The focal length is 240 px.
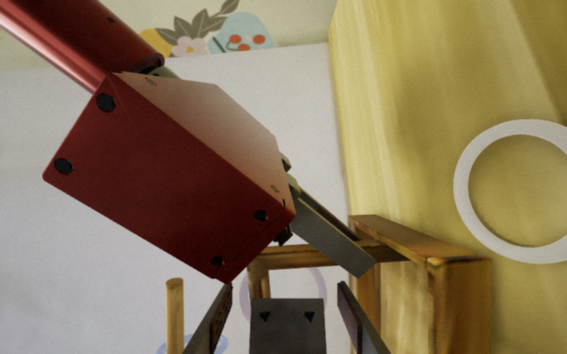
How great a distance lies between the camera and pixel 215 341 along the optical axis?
14.7cm

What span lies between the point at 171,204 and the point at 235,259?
3.2 centimetres

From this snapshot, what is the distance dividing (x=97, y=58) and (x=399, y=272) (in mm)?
278

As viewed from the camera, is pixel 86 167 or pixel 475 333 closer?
pixel 86 167

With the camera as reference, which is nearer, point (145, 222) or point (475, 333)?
point (145, 222)

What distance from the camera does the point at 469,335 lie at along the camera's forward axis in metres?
0.140

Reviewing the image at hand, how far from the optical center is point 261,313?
85 millimetres

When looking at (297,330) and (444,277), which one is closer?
(297,330)

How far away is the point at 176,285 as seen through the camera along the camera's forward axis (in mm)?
246

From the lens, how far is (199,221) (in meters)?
0.085

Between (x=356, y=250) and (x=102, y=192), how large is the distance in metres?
0.157

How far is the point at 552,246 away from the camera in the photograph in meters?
0.104

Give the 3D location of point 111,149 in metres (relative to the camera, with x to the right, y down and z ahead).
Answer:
(-0.053, -0.009, 0.073)

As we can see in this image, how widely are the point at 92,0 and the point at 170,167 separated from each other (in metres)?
0.114

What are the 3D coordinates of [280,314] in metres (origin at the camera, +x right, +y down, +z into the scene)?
(-0.001, 0.050, 0.087)

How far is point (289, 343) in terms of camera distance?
0.083 m

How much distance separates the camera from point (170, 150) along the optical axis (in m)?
0.075

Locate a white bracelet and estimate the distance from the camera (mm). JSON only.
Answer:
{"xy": [554, 254], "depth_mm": 103}
